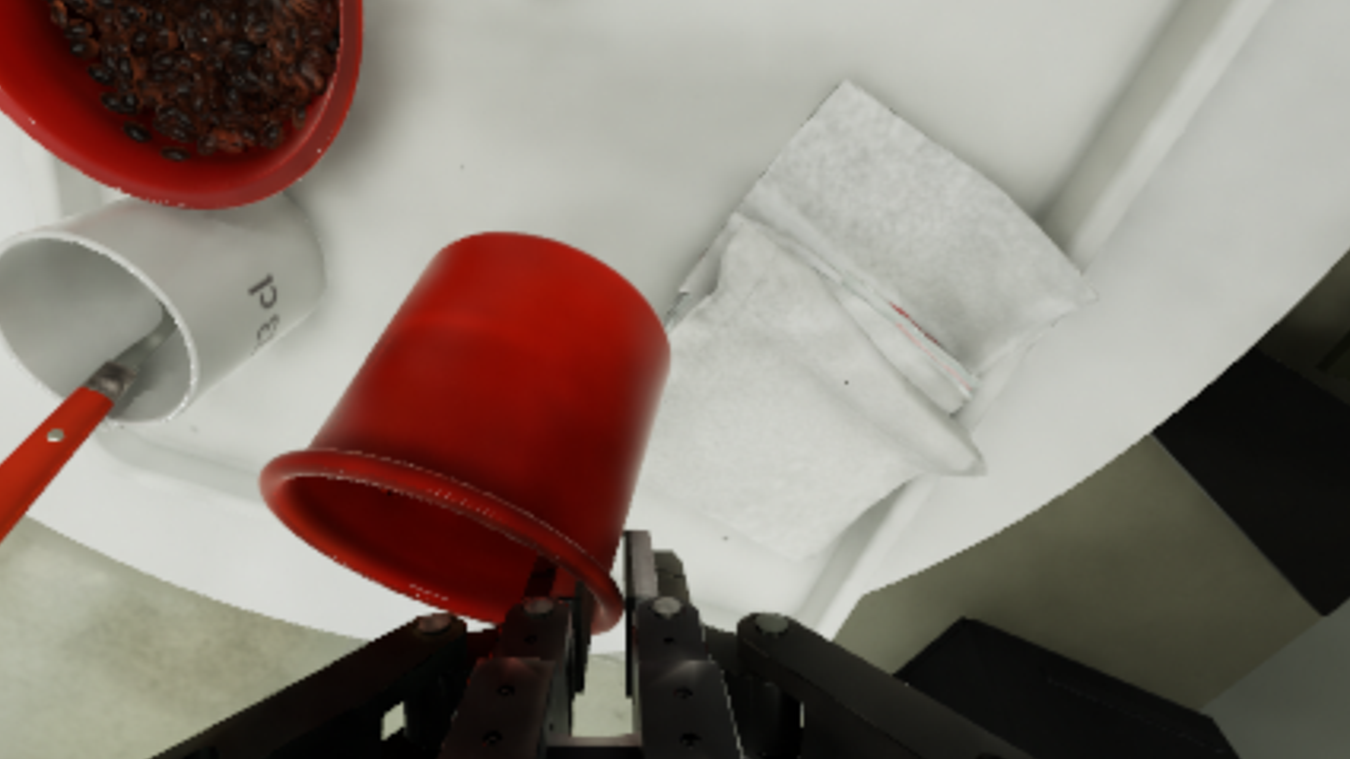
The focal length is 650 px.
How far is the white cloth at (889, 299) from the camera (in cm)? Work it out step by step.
Actual size ≈ 20.5 cm
Opposite edges: (730, 526), (980, 171)
Apparent size = √((980 - 730)² + (526 - 171)²) = 434 px
Distance = focal length × actual size / apparent size = 650 × 20.5 / 434 = 30.7 cm
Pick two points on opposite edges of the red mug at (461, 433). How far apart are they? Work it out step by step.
Actual size ≈ 11.1 cm
Opposite edges: (429, 606), (500, 232)
Apparent size = √((500 - 429)² + (606 - 232)²) = 381 px
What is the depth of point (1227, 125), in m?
0.260
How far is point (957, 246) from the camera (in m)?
0.284
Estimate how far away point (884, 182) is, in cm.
27.7
